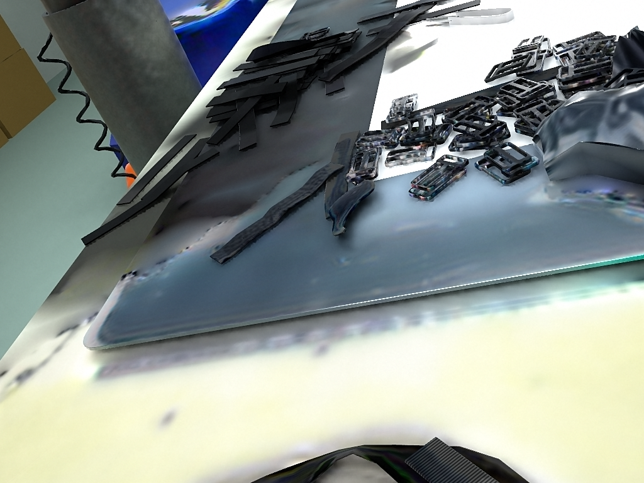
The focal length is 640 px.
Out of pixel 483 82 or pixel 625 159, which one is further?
pixel 483 82

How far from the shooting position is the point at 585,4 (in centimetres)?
54.4

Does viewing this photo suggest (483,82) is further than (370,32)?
No

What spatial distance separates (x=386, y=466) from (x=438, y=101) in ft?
1.065

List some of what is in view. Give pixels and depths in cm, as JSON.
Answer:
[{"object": "black strap", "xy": [246, 235], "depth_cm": 42.8}, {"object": "black clip", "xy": [455, 168], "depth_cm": 39.5}]

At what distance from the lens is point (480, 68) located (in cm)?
51.7

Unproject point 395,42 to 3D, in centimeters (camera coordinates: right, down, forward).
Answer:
(7.4, -20.2, 64.4)

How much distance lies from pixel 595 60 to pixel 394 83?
17.8 centimetres

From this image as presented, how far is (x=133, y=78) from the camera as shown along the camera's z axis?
883 millimetres

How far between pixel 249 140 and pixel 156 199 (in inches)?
3.81

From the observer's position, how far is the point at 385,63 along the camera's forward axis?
0.606 m

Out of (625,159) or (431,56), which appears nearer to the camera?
(625,159)

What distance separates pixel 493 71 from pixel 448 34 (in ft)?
0.426

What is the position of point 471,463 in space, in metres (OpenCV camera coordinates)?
(0.055, 0.082, 0.234)

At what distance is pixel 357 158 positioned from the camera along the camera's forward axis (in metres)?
0.455

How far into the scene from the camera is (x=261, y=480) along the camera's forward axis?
272mm

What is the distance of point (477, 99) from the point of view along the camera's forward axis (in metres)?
0.460

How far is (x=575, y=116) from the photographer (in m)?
0.347
